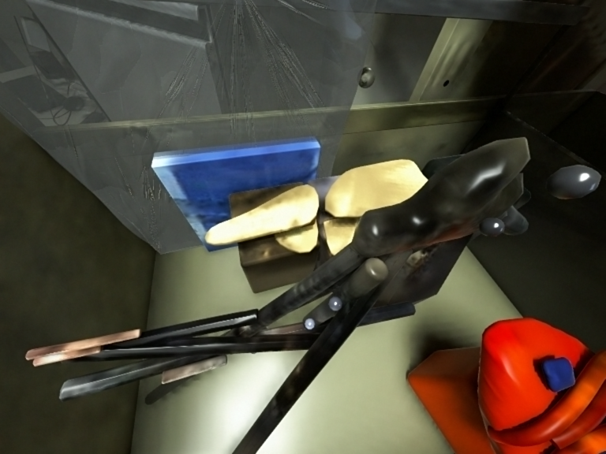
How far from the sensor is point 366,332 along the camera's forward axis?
0.240 meters

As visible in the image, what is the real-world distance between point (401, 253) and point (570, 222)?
0.280 meters

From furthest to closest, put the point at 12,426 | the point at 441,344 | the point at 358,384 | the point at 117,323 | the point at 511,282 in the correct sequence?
1. the point at 511,282
2. the point at 441,344
3. the point at 358,384
4. the point at 117,323
5. the point at 12,426

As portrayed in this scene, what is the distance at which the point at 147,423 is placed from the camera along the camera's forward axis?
184mm

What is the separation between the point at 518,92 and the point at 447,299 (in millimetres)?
312

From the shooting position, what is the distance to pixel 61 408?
0.129m

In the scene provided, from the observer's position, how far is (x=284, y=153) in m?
0.189

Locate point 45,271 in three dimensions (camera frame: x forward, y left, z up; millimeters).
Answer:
(136, 175, -30)

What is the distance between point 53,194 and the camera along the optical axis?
0.152 metres

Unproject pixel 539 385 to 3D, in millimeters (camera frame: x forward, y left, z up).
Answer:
(102, -120, -81)

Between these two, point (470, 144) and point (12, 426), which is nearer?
point (12, 426)

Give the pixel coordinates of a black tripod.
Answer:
(474, 192)

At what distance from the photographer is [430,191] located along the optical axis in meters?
0.061

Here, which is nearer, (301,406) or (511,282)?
(301,406)

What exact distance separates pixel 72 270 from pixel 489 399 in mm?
291

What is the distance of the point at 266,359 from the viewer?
218 millimetres

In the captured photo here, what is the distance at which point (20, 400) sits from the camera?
110 mm

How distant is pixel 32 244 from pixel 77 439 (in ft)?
0.440
